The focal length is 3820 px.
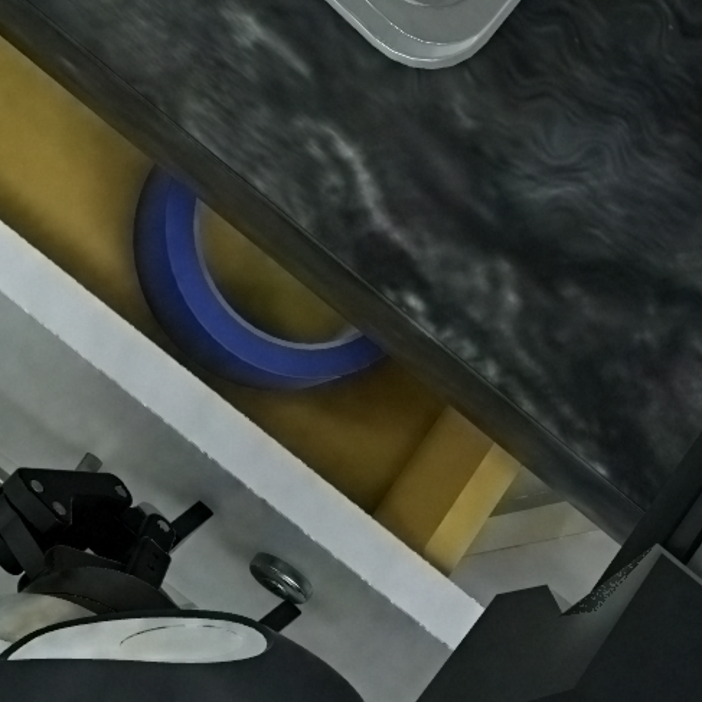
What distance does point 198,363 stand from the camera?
137.2cm

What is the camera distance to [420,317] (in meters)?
1.24

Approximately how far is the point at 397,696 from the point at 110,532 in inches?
6.15

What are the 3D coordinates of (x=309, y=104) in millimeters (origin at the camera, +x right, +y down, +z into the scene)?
(-14, -80, 1238)

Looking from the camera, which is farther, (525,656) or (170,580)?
(170,580)

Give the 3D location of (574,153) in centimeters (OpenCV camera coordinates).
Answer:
(7.4, -6.6, 127.1)

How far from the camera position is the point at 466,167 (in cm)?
125.6

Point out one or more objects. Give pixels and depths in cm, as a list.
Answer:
- blue tape roll (214, 338): 134.0 cm

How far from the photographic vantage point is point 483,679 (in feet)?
2.15

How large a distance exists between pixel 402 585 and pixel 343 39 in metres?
0.18

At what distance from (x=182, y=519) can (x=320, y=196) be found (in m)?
0.13

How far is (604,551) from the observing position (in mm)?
1341

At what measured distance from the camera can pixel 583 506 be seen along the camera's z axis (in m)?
1.29

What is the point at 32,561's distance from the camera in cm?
121.4

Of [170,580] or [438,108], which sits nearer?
[438,108]

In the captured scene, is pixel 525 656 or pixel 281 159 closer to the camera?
pixel 525 656

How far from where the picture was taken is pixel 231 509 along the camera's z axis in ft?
4.24

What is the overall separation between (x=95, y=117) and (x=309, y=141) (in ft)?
0.52
